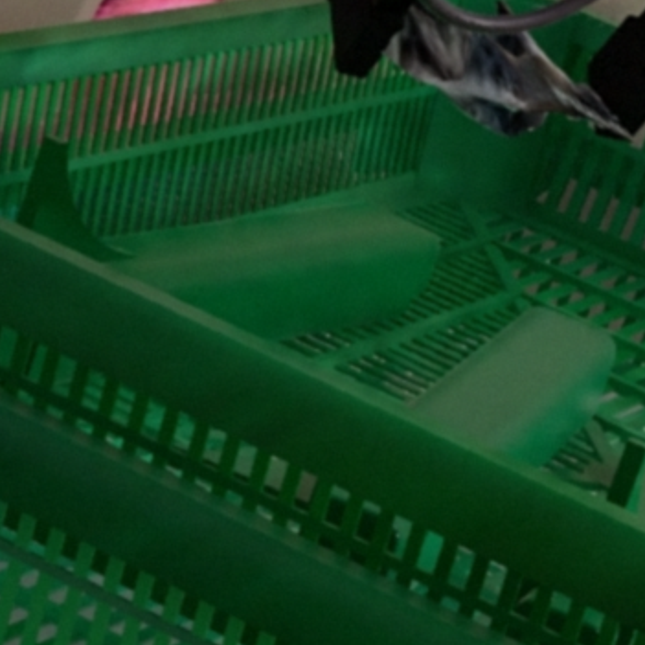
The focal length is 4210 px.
**If I'm looking through this camera, how far away is the spot at (441, 236)? A rough figure will do.**
107 cm

**Does the crumpled patterned material at (520, 87) or the spot at (199, 46) sit farther from the camera?**
the spot at (199, 46)

**Guess how far the spot at (298, 414) is from the lens. A rough figure will do.**
72 cm

**From where this photo was taken, how far away is the spot at (322, 585)? A rough figure will do.**
72 cm

**What is the distance between the spot at (298, 414) and the crumpled patterned material at (520, 87), measured point to point? A rough figure will do.**
11 cm

**Estimate how far the spot at (285, 487) lies from the spot at (441, 236) in the physical scene. A rough figure will do.**
34 cm

